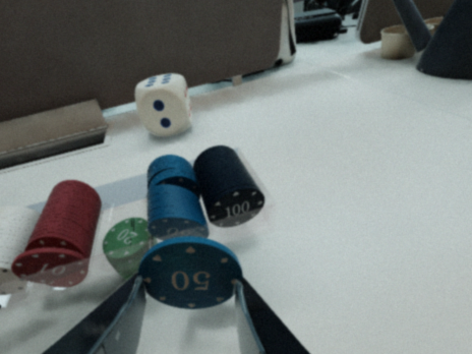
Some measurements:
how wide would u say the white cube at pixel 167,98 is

Approximately 9.9 centimetres.

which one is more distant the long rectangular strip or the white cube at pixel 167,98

The long rectangular strip.

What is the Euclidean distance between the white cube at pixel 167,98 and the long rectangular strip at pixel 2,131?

Approximately 37.2 centimetres.

